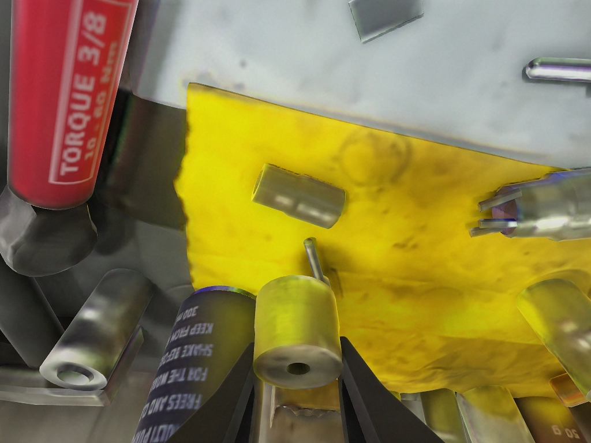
In the comparison between the pronged metal cylinder at (557, 203) and the torque wrench at (78, 43), the closer to the camera is the torque wrench.
The distance from the pronged metal cylinder at (557, 203) to the torque wrench at (78, 43) is 17.1 centimetres.
Looking through the camera, the spot at pixel (49, 277) is about 20.1 centimetres away.
The image puts the spot at pixel (12, 335) at a depth of 17.8 centimetres.
The range from the camera to the spot at pixel (535, 225) is 13.0 centimetres.
The distance of the spot at pixel (393, 126) from the spot at pixel (49, 277) is about 21.7 centimetres.
The spot at pixel (543, 143) has a depth from the camera of 13.4 centimetres.
The spot at pixel (325, 210) sits 13.7 centimetres from the camera.
